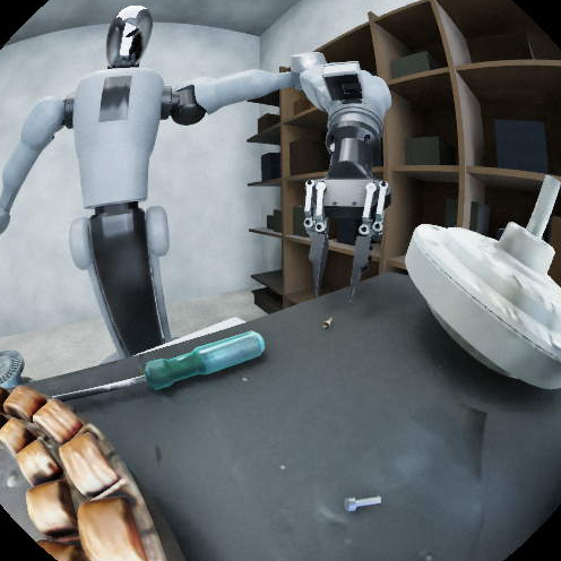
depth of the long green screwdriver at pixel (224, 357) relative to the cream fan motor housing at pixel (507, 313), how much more Close to 6.2 centimeters.
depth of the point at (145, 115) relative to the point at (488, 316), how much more Close to 34.4 centimeters.
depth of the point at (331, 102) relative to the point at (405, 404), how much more Close to 15.9 centimeters.
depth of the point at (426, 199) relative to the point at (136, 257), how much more Close to 40.4 centimeters.
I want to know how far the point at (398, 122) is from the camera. 75.6 centimeters from the camera.
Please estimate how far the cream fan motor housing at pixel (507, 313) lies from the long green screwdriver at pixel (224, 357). Best guess: 16.3 centimeters.
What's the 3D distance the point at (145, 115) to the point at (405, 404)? It's about 68.4 centimeters.
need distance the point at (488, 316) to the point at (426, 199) My estimate is 108.8 centimeters.
